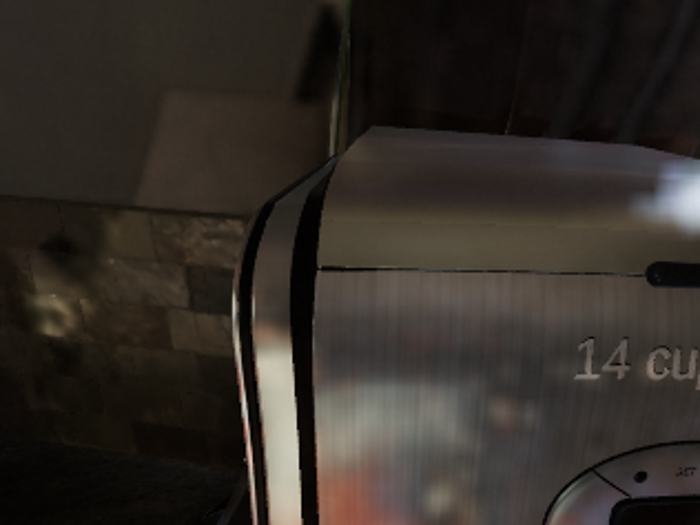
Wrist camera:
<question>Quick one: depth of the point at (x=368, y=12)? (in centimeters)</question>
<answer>33.4</answer>
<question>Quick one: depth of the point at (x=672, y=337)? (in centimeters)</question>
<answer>7.0</answer>
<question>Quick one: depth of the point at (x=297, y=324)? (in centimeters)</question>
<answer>10.2</answer>
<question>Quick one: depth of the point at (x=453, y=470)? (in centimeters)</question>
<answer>7.9</answer>
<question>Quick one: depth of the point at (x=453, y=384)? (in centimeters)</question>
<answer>7.5</answer>
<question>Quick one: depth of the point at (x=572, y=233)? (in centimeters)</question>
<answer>7.8</answer>
